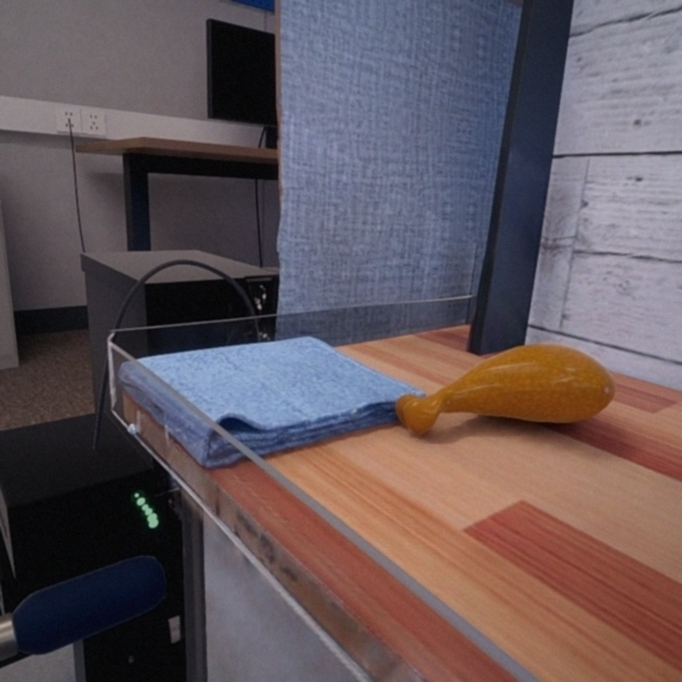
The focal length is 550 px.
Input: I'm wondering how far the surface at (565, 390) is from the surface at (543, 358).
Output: 0.018 m
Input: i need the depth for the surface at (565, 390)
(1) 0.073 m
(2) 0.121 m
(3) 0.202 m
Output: 3
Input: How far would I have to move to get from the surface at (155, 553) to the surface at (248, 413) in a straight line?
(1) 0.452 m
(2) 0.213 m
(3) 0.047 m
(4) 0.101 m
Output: 1
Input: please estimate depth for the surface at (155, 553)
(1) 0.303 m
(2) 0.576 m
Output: 2
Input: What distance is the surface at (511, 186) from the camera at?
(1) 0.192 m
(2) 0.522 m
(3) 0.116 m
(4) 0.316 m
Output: 4
